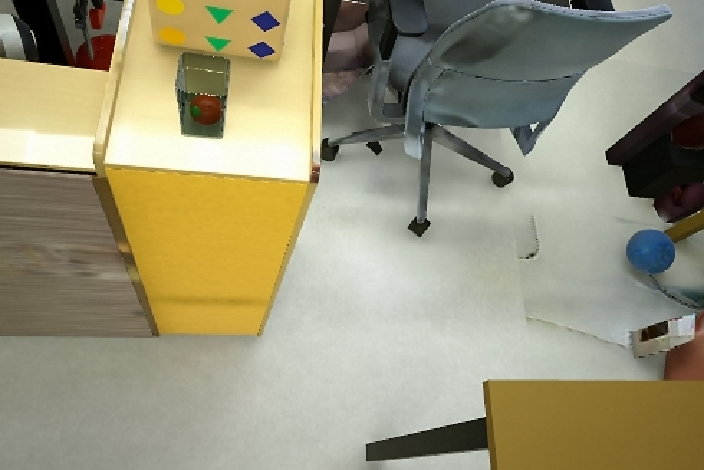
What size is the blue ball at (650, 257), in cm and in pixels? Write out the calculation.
True size ≈ 16.1 cm
Edge pixels: (650, 228), (650, 274)
Size in the image = 274 − 228 = 46 px
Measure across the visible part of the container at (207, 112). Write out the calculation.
True size ≈ 5.8 cm
Edge pixels: (175, 93), (226, 98)
Size in the image = √((226 − 175)² + (98 − 93)²) = 51 px
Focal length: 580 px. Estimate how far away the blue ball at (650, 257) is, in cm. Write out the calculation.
Depth = focal length × true size ÷ size in the image = 580 × 16.1 ÷ 46 = 203.0 cm
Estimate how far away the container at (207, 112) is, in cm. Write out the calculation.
Depth = focal length × true size ÷ size in the image = 580 × 5.8 ÷ 51 = 66.0 cm
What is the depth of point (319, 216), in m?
1.874
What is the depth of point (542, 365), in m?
1.864
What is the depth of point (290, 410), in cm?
159.5
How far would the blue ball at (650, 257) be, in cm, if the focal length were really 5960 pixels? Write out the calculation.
Depth = focal length × true size ÷ size in the image = 5960 × 16.1 ÷ 46 = 2086.0 cm
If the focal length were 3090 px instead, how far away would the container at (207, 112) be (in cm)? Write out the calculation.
Depth = focal length × true size ÷ size in the image = 3090 × 5.8 ÷ 51 = 351.4 cm
